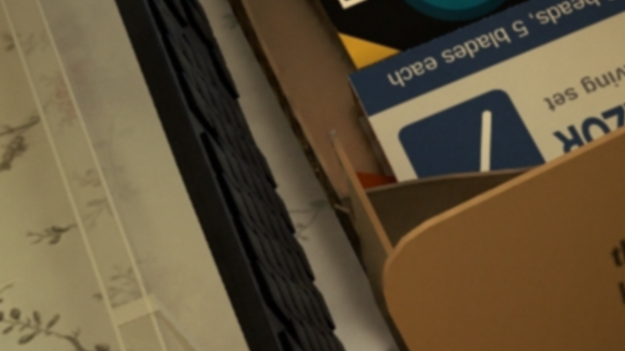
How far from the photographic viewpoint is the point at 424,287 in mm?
338

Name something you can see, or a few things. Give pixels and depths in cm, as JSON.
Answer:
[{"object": "long black strip", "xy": [193, 88], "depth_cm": 63.3}, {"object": "clear container", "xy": [172, 279], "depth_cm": 46.5}]

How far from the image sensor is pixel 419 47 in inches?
28.50

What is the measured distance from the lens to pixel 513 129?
692 mm

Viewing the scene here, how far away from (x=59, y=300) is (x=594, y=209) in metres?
0.424

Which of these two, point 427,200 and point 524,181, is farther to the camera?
point 427,200

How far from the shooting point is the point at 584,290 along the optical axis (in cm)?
34.9

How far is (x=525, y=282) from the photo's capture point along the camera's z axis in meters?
0.344

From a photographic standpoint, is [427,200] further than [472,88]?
No

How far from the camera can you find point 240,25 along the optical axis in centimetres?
78.6

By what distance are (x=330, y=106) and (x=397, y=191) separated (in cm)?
13.9

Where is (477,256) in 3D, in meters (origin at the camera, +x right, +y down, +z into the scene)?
(0.031, 0.015, 0.337)

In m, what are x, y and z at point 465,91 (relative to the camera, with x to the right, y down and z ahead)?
(0.060, -0.033, 0.707)

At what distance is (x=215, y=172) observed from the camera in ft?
1.988

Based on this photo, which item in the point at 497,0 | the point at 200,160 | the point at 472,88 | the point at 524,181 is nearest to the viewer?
the point at 524,181

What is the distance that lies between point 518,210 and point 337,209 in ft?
0.960

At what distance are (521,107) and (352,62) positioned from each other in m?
0.088

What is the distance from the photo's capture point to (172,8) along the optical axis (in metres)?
0.700
